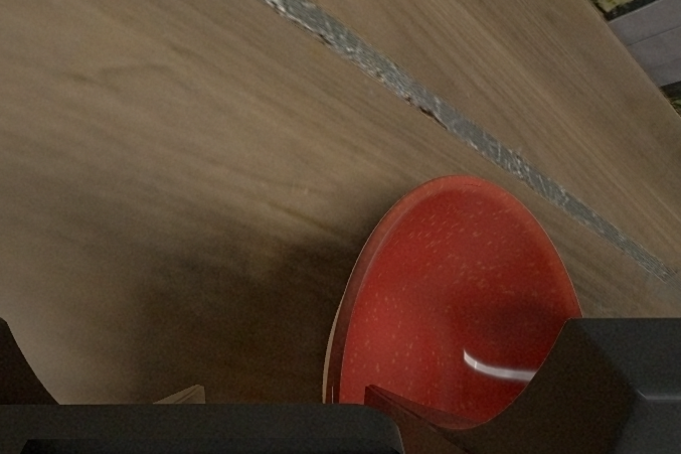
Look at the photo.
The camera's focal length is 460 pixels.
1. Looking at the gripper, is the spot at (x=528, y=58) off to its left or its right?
Right
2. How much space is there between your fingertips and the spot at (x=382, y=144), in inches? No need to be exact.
5 in
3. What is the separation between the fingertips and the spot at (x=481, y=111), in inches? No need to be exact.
9 in
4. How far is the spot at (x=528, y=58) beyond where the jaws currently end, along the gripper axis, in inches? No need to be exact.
10 in
